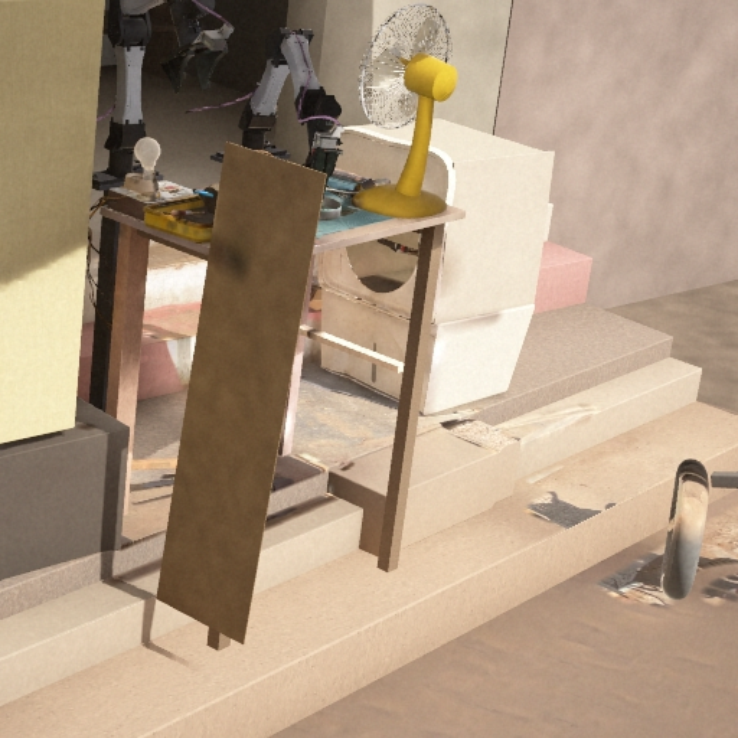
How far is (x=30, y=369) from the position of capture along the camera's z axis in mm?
4339

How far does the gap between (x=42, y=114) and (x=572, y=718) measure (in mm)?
2153

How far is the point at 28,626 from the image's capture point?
4.451 m

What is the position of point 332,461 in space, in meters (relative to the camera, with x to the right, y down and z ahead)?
(-0.107, 0.271, 5.394)

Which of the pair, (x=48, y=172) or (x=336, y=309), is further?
(x=336, y=309)

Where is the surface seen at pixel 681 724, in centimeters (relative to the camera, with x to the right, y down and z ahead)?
(84.6, 96.3, 501.7)

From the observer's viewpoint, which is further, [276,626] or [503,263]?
[503,263]

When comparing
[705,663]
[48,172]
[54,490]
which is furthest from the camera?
[705,663]

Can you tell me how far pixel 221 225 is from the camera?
4269 mm

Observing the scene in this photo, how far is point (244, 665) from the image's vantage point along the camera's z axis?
465.4cm

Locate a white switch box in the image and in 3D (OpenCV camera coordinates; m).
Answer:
(139, 182), at (-0.549, -0.446, 4.421)

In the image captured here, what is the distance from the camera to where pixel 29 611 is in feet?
14.821

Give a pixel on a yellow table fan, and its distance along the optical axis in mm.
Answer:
(434, 84), 4639 mm

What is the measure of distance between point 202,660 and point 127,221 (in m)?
1.117

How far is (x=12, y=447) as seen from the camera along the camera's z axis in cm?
441.2

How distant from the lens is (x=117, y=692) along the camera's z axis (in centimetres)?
446.0

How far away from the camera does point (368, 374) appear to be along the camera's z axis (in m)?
5.952

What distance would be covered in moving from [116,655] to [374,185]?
1.394m

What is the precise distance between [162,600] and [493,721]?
3.138 feet
